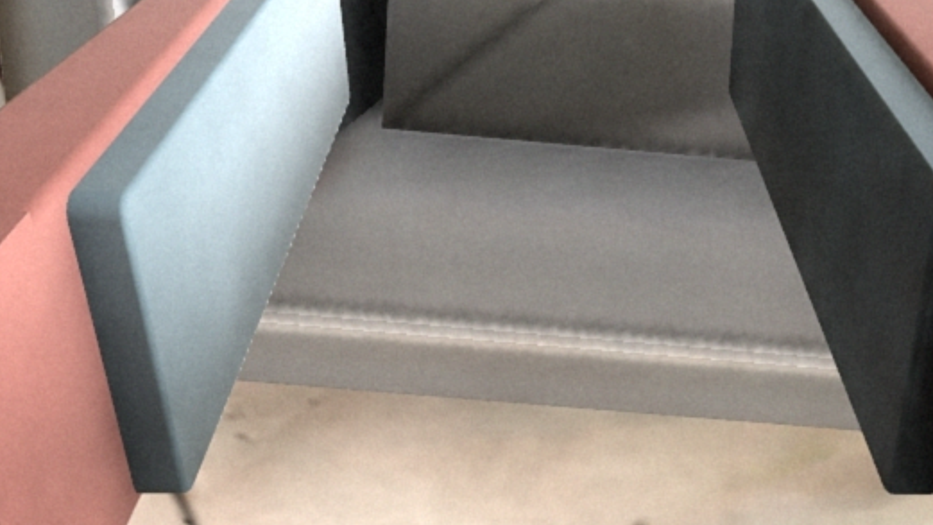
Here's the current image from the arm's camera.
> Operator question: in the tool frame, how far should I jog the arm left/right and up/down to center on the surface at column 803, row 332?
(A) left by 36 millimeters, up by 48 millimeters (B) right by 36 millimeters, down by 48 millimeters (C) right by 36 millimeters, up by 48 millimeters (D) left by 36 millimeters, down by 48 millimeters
B
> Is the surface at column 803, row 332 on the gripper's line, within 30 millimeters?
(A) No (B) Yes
A
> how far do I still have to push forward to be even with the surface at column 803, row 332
14 millimeters.
